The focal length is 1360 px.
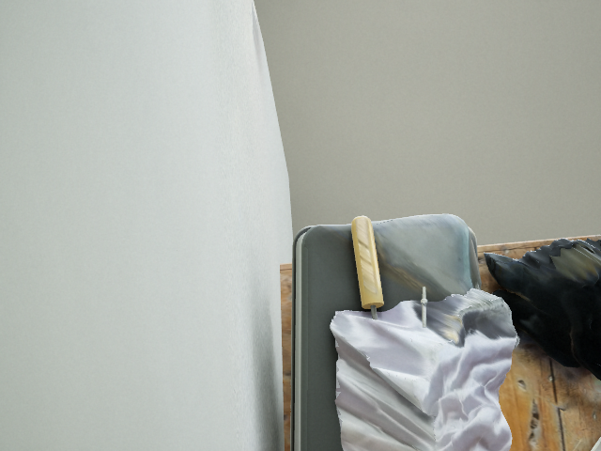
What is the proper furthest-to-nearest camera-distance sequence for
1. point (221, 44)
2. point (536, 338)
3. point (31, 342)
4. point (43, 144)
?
point (536, 338)
point (221, 44)
point (43, 144)
point (31, 342)

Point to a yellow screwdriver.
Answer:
(364, 253)

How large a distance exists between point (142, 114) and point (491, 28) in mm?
1642

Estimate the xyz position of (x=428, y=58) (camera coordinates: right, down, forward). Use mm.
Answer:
(215, -280, 2287)

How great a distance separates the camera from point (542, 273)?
138.9 centimetres

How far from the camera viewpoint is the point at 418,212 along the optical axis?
220.1 cm

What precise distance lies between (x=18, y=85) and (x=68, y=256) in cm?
8.1

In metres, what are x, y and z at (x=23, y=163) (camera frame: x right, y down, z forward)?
(-0.091, -0.021, 0.449)

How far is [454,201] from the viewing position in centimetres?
220.3

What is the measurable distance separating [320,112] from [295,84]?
0.221 ft

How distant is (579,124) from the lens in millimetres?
2233

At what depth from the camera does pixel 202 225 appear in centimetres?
98.8

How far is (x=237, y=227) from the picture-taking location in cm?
124.7

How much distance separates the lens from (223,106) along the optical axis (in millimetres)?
1233

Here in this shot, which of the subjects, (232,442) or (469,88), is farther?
(469,88)

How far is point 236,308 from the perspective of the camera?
1.18 m

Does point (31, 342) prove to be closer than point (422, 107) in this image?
Yes

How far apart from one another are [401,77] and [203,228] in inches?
52.45
